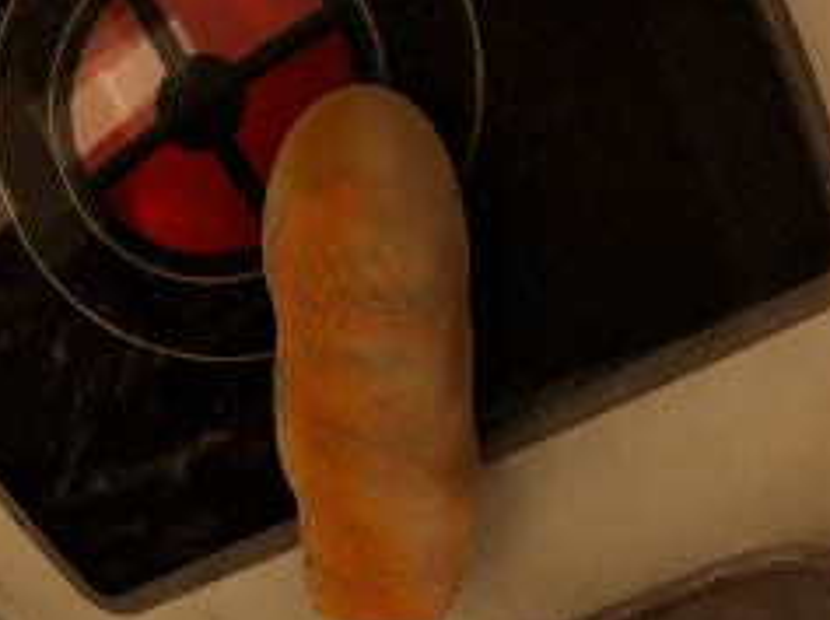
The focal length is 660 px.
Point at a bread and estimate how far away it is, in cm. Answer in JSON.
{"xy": [393, 246], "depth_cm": 8.0}
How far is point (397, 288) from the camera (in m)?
0.082
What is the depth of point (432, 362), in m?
0.090
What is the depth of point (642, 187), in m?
0.099
